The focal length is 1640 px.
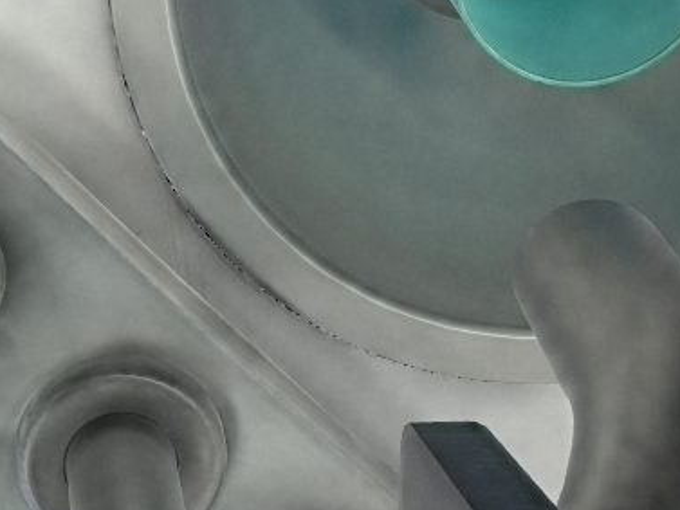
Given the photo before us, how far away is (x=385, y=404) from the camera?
1.060 feet

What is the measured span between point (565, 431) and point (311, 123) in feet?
0.262

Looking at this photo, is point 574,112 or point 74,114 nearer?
point 74,114

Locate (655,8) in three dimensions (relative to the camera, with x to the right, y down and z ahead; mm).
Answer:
(57, -45, 313)

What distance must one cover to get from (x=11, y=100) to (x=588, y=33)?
110mm

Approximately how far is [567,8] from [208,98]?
0.078m

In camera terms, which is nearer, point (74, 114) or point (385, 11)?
point (74, 114)

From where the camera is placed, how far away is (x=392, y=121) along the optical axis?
0.354m

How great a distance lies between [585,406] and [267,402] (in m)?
0.128

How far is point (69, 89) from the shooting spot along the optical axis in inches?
11.53

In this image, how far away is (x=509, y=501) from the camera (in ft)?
0.367

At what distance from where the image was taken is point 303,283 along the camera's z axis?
1.008ft

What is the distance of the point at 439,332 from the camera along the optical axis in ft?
1.033

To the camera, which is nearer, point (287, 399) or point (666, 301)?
point (666, 301)

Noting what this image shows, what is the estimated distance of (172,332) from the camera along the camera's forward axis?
0.966 feet

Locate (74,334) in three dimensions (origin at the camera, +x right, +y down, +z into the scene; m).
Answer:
(-0.047, 0.014, 0.292)

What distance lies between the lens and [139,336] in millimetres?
294
